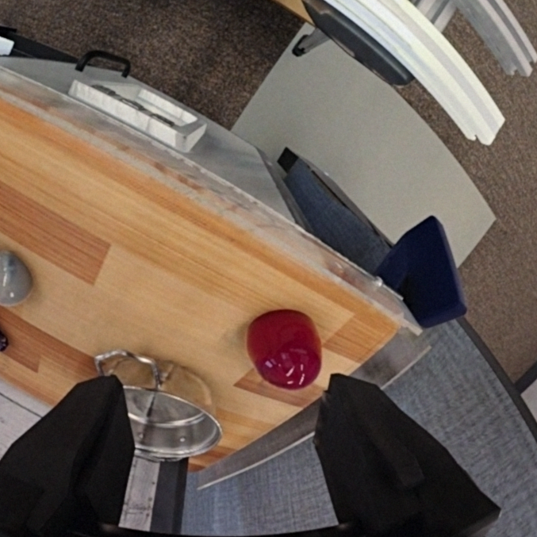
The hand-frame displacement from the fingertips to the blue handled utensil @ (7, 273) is one hundred seventeen millimetres left, twenty-three millimetres up and sixty-seven millimetres forward.
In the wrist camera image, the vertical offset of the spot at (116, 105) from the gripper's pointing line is one hundred thirty-two millimetres up.
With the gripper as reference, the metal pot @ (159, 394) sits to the left.
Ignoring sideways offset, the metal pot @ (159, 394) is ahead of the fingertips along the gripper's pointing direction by one hundred fifteen millimetres.
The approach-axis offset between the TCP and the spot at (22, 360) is one hundred eleven millimetres.
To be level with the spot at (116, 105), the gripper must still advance one hundred forty-nine millimetres.
